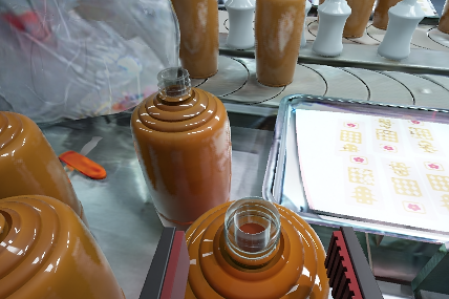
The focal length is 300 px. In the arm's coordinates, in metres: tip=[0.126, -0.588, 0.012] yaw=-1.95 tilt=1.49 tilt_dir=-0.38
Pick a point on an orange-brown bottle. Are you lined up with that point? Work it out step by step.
Orange-brown bottle: pixel (174, 179)
Spot straight below the gripper: (255, 270)
Error right in the picture ≈ -0.064 m
Error up in the picture ≈ 0.106 m
Picture right, in the arm's axes = (cos(yaw), sin(yaw)) = (cos(-1.95), sin(-1.95)) = (-0.370, -0.929)
Picture up, in the arm's axes = (-sin(yaw), cos(yaw)) = (0.929, -0.370)
Move = error right * picture right + error up * picture up = -0.064 * (-0.370, -0.929) + 0.106 * (0.929, -0.370) = (0.122, 0.020) m
New position = tip + move = (0.126, -0.588) + (0.122, 0.020) = (0.248, -0.568) m
Length of the move = sqrt(0.122^2 + 0.020^2) = 0.124 m
Lined up (within 0.02 m)? 0.124 >= 0.02, so no
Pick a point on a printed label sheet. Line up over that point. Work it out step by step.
Printed label sheet: pixel (356, 149)
Spot straight below the gripper: (255, 270)
Error right in the picture ≈ 0.141 m
Error up in the picture ≈ 0.224 m
Picture right, in the arm's axes = (cos(yaw), sin(yaw)) = (cos(-1.95), sin(-1.95)) = (-0.370, -0.929)
Picture up, in the arm's axes = (-sin(yaw), cos(yaw)) = (0.929, -0.370)
Move = error right * picture right + error up * picture up = 0.141 * (-0.370, -0.929) + 0.224 * (0.929, -0.370) = (0.156, -0.214) m
New position = tip + move = (0.126, -0.588) + (0.156, -0.214) = (0.282, -0.802) m
Length of the move = sqrt(0.156^2 + (-0.214)^2) = 0.265 m
Lined up before the move (within 0.02 m)? 0.265 >= 0.02, so no
